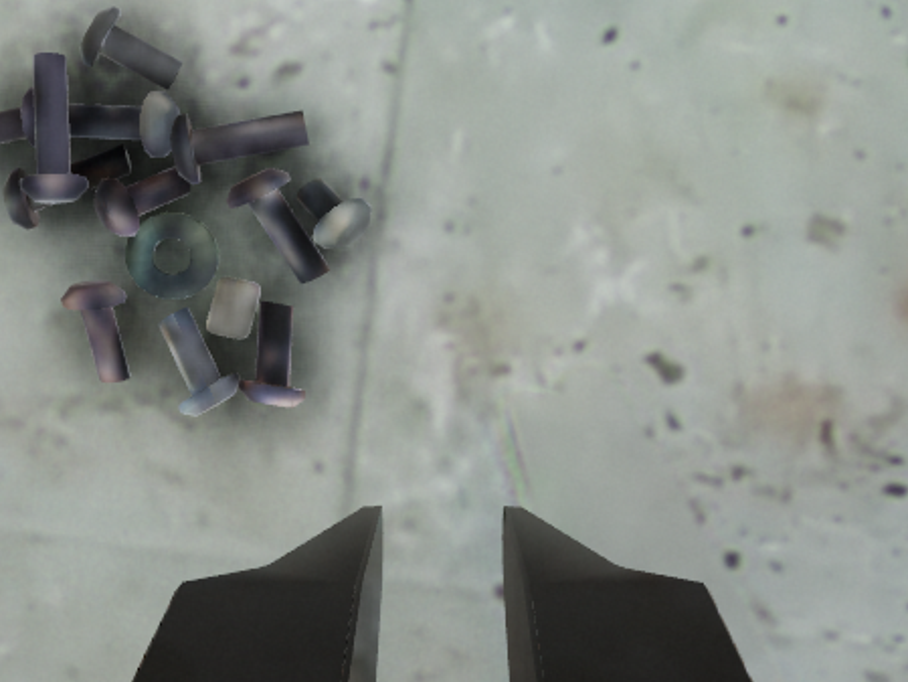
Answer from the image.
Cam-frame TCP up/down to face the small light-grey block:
Up.
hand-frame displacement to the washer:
0.042 m left / 0.019 m up / 0.056 m forward.
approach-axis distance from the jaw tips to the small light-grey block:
0.054 m.
